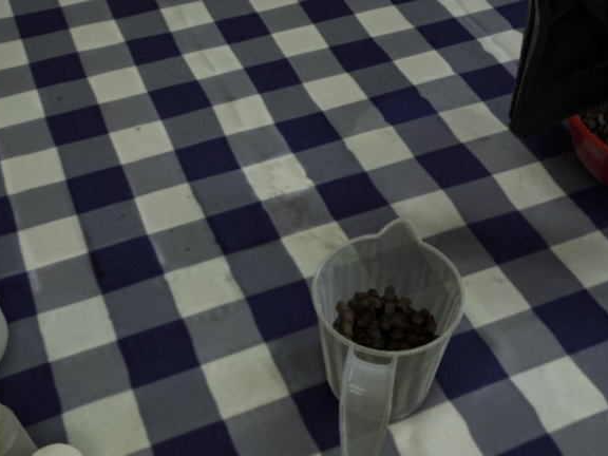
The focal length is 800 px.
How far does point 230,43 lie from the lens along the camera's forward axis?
0.736m

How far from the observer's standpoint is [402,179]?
0.616m

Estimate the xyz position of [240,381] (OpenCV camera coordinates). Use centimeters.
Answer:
(-4.0, 9.6, 49.6)

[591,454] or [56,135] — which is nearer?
[591,454]

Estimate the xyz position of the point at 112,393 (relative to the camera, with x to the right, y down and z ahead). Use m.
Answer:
(-0.118, 0.102, 0.490)

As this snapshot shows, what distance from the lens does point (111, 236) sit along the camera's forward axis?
576mm

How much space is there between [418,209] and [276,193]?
10.8 cm

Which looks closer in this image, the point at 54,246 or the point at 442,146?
the point at 54,246

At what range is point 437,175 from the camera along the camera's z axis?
0.620m

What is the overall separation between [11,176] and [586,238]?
1.431 ft

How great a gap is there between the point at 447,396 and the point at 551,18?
0.783 ft

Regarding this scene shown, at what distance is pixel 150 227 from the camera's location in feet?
1.911

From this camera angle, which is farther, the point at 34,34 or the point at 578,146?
the point at 34,34

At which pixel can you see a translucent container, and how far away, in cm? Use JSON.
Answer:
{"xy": [381, 375], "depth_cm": 40.9}

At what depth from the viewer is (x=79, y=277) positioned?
55.1 centimetres

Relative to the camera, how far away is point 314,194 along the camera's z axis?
605 mm

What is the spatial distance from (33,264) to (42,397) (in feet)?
0.359

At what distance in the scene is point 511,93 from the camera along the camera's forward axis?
27.10 inches
